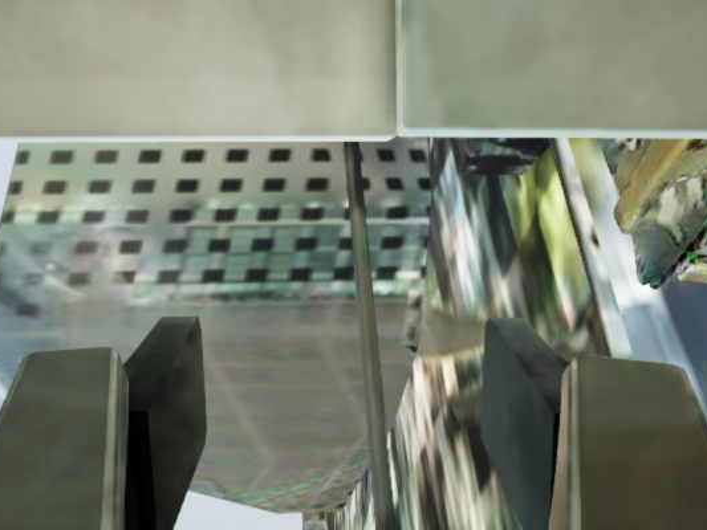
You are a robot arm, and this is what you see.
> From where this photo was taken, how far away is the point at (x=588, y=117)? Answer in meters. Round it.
0.14
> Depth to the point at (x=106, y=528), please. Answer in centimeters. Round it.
4
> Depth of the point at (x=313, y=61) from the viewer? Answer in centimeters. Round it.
15
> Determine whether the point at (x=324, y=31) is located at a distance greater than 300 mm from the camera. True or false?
false
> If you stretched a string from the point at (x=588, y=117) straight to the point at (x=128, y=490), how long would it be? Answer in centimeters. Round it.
10
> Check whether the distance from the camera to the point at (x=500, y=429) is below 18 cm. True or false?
true
